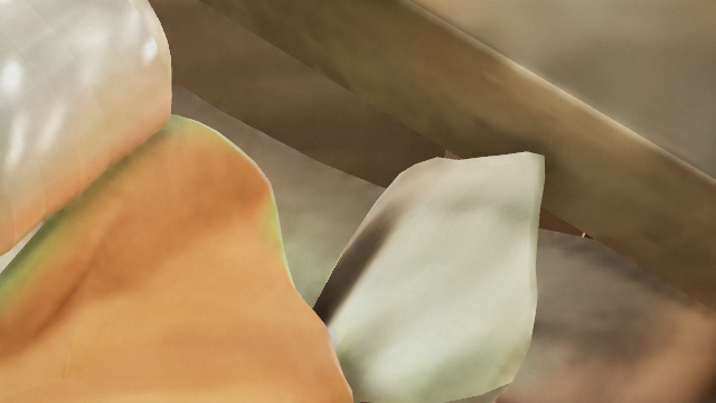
How much distance separates the camera from the surface at (383, 335)?
Answer: about 54.4 cm
How much distance separates the camera from the surface at (198, 167)?
Answer: about 54.6 cm
How much distance separates the camera from the surface at (302, 225)?
Answer: about 61.3 cm
How much distance separates the camera from the surface at (534, 119)?
Answer: about 54.8 cm
How much distance separates the camera from the surface at (450, 326)?
Answer: about 53.8 cm
